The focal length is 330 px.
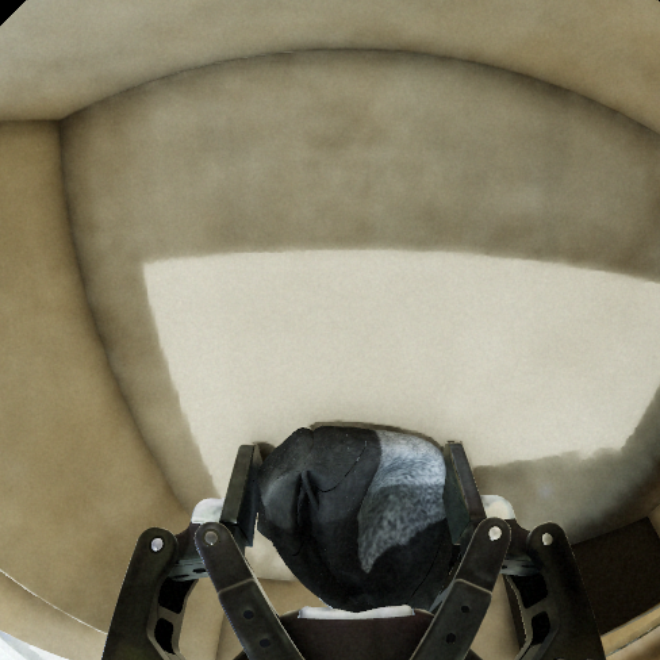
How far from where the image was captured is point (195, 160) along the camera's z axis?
0.080m

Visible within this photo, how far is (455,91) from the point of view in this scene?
6.8cm

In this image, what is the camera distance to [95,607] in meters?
0.069

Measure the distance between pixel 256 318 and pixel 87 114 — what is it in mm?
95

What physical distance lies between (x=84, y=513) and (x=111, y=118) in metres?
0.137

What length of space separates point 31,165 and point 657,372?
275mm

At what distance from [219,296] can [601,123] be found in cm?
13.8

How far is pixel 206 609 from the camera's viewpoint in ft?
0.513

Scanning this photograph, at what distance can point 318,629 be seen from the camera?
59 millimetres

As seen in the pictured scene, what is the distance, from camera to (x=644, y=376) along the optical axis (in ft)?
0.349

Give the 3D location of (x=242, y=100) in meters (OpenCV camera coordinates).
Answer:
(-0.024, -0.063, 0.072)

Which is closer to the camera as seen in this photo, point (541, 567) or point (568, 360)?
point (541, 567)

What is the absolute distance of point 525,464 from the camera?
0.133 metres

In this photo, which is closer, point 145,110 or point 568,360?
point 145,110

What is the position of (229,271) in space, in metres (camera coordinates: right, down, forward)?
(-0.031, -0.018, 0.096)

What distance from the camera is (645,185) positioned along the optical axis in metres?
0.070

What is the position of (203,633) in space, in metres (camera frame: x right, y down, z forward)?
(-0.091, 0.205, 0.142)

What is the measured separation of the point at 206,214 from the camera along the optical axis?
88mm

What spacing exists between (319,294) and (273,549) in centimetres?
18.1

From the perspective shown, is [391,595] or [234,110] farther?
[391,595]

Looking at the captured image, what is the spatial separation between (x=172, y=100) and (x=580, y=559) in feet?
1.305
